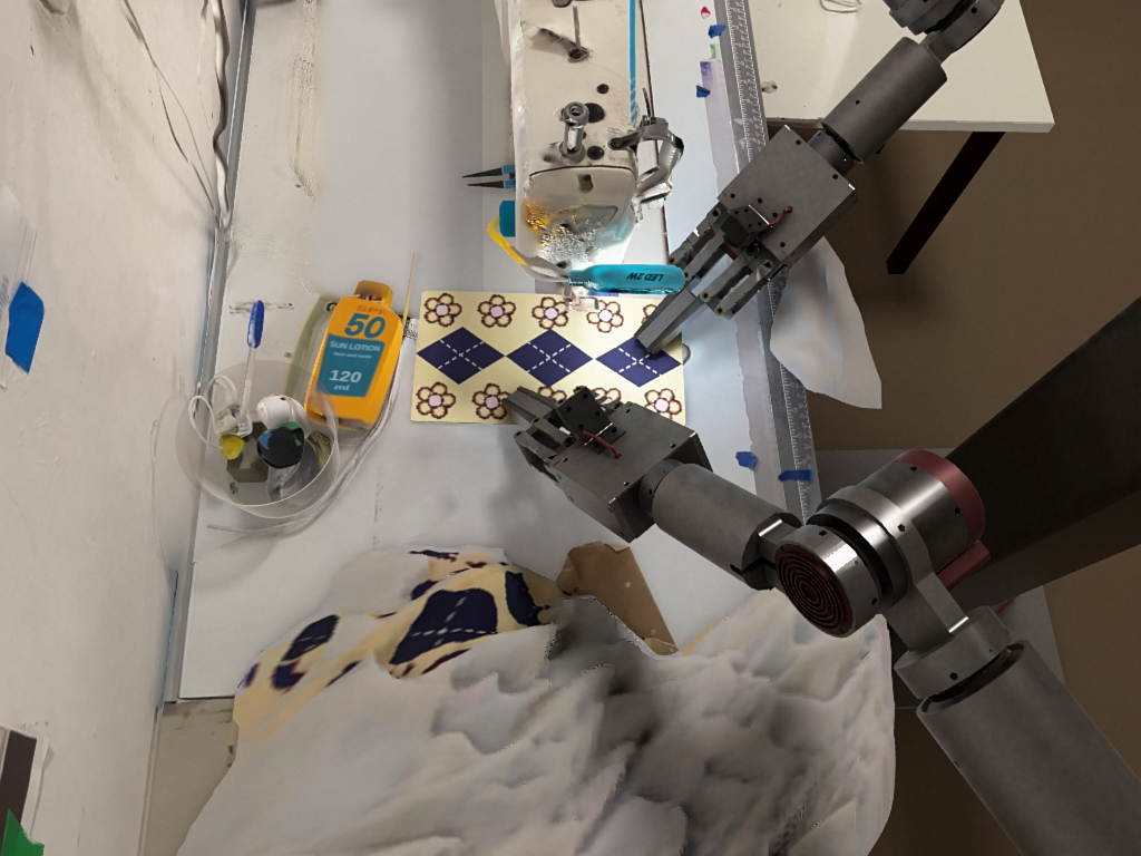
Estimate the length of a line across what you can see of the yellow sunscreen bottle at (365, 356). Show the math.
Actual size ≈ 6.6 cm
Edges: (322, 342), (395, 367)
Size in the image = √((395 - 322)² + (367 - 342)²) = 77 px
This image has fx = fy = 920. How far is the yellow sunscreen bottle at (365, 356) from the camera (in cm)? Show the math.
Distance = focal length × actual size / size in the image = 920 × 6.6 / 77 = 78.9 cm
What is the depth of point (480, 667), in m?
0.69
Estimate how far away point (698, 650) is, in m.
0.72
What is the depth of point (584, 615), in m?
0.72
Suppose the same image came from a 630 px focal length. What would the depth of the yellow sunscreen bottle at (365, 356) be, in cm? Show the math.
Distance = focal length × actual size / size in the image = 630 × 6.6 / 77 = 54.0 cm
